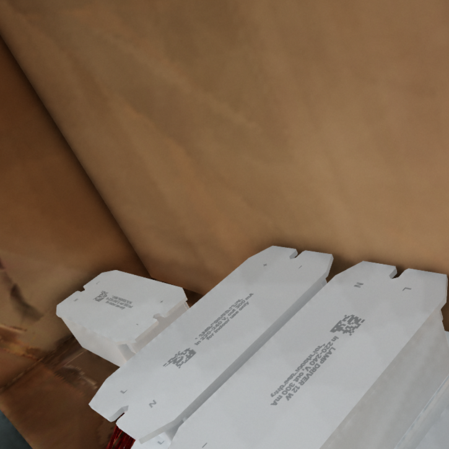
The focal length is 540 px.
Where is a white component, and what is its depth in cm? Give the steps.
Position in the image: (338, 363)
Endpoints: (265, 342), (400, 441)
Apparent size = √((400 − 265)² + (441 − 342)²) = 167 px
Real size ≈ 4.4 cm
Depth = focal length × real size ÷ apparent size = 540 × 4.4 ÷ 167 = 14.2 cm
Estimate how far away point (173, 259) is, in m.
0.289
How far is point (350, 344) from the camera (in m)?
0.141
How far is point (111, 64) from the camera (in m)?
0.207
